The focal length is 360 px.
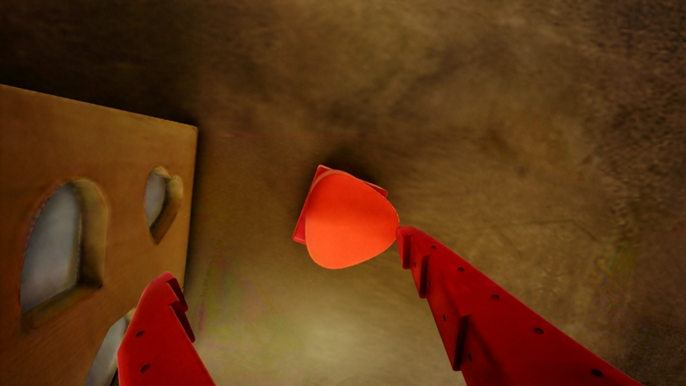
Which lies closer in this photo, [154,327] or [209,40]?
[154,327]

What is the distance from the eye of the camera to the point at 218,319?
216 millimetres

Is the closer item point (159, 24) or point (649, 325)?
point (159, 24)

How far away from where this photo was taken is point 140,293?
154 millimetres

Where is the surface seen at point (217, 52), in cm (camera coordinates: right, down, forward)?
(-6.9, -7.7, 20.0)

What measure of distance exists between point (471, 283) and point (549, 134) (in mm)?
177

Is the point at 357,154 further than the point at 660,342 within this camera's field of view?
No

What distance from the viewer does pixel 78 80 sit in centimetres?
19.7

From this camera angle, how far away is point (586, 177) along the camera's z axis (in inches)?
8.66

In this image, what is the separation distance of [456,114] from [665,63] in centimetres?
12.8

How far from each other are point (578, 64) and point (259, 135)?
7.45 inches

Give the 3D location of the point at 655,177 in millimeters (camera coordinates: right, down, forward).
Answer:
(191, -9, 223)

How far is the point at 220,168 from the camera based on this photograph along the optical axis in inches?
8.13

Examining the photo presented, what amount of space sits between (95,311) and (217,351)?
0.111 m

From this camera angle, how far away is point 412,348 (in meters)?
0.225

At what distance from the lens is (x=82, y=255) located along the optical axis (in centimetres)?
12.4

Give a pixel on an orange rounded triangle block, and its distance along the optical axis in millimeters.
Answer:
(331, 230), 140 millimeters

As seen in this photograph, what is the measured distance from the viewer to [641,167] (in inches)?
8.72
